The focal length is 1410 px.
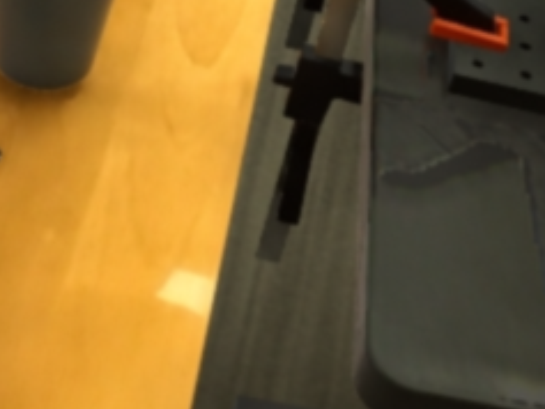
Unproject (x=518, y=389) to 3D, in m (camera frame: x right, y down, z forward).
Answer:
(0.102, 0.077, 0.593)

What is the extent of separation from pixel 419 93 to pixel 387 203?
8.9 cm

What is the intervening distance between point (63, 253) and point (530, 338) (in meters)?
0.22

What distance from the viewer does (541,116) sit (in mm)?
732

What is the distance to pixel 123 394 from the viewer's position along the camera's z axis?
0.62 meters

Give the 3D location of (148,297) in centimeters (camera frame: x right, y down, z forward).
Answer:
(-5.9, 4.4, 66.4)

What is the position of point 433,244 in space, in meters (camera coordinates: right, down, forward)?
(0.073, 0.018, 0.646)

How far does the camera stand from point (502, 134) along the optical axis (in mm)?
714

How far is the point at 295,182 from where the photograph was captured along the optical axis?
82.7 centimetres

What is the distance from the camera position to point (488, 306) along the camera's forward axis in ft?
2.05

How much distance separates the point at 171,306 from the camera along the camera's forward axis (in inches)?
26.09

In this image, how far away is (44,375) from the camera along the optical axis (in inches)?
24.33

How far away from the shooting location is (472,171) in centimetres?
68.9

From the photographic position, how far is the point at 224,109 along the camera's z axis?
77.4 cm
